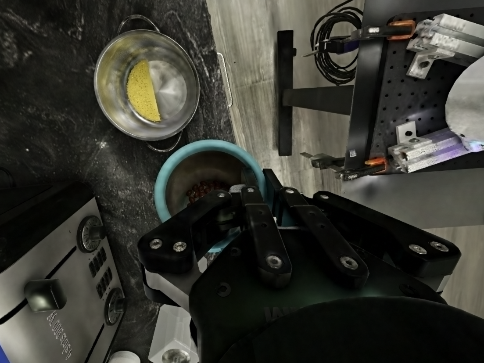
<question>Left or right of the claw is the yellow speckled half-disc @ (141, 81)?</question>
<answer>left</answer>
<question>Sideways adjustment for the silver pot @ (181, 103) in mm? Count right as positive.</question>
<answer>-83</answer>
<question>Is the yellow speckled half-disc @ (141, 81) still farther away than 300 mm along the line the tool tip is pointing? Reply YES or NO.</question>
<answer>NO</answer>
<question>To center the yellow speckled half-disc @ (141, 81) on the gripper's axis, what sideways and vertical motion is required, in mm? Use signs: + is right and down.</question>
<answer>(-137, -76)</answer>
